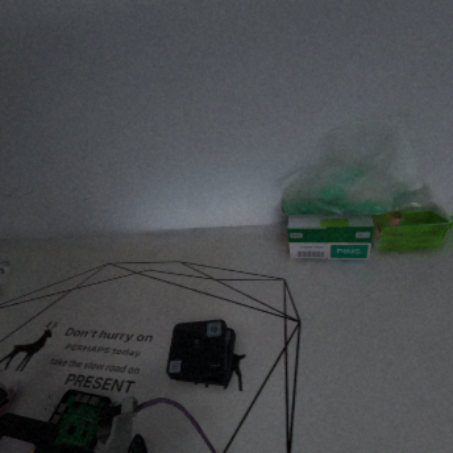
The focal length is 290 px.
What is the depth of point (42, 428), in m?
0.384
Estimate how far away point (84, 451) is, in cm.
32.0
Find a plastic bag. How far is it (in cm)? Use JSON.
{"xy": [339, 165], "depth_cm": 65.7}
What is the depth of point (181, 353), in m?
0.554
